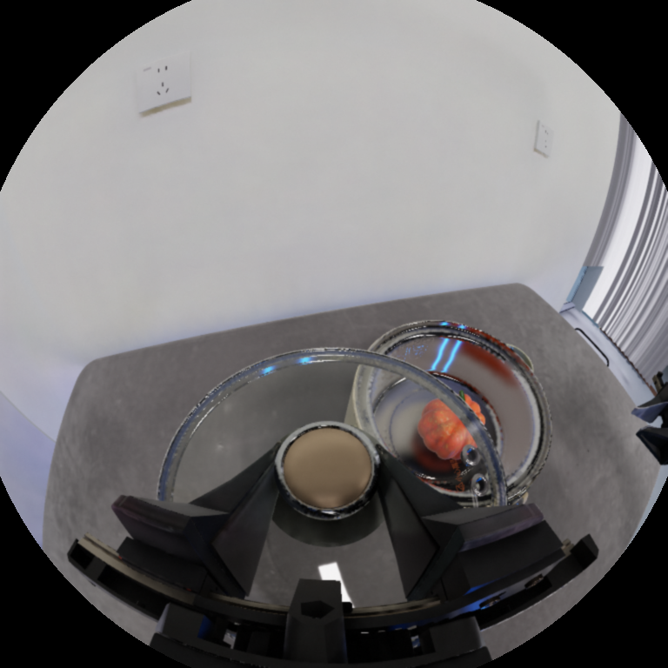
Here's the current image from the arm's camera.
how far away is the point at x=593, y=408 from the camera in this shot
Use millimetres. 321
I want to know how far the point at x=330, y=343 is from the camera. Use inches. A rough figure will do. 19
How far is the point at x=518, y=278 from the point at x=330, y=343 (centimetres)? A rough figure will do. 71
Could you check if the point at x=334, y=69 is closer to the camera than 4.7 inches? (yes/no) No
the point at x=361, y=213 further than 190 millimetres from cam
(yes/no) Yes
